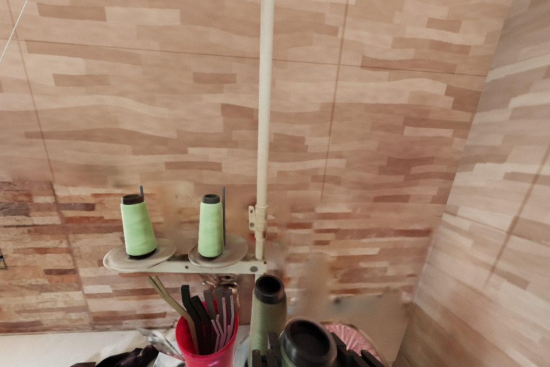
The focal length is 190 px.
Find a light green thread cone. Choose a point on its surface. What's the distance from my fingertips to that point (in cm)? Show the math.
Where the fingertips would meet: at (302, 345), depth ≈ 15.5 cm
Light green thread cone: at (137, 236), depth ≈ 32.9 cm
Forward = object depth − fingertip depth = 32.9 − 15.5 = 17.4 cm
Right of the fingertips ≈ -25.0 cm
Down from the fingertips ≈ -5.6 cm
Total distance = √(forward² + right² + down²) = √(17.4² + (-25.0)² + (-5.6)²) = 31.0 cm
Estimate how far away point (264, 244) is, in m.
0.356
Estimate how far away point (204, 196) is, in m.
0.331
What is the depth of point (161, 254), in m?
0.357
